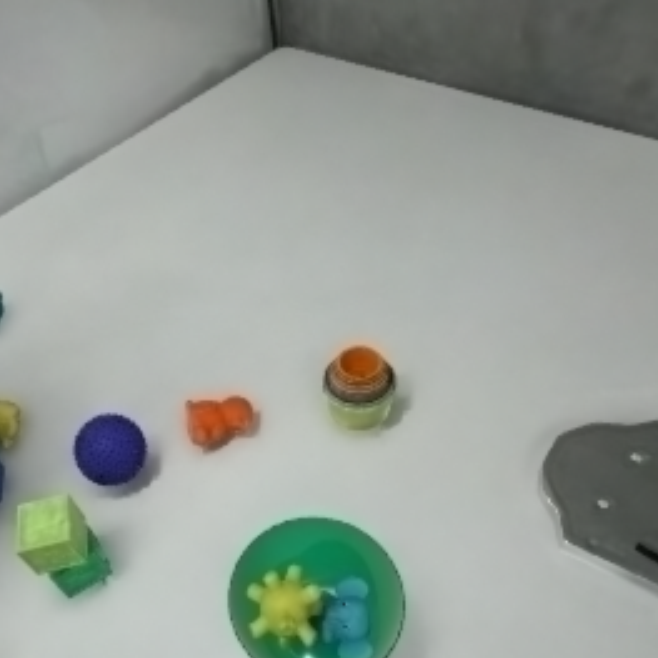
Query: State how much farther from the camera the surface at (146, 146) is than the light green block at pixel (46, 526). Round it.
Result: 71 cm.
Query: Would you say the blue animal toy at pixel (334, 624) or the surface at (148, 83) is farther from the camera?
Result: The surface at (148, 83).
Query: Calculate the distance from the light green block at pixel (46, 526) to the surface at (148, 83). Round it.
Result: 101 cm.
Query: dist the surface at (436, 201) to the blue animal toy at pixel (334, 624)? Round it.
Result: 70 cm.
Query: Depth reading at the surface at (21, 141)? Round it.
Result: 109 cm.
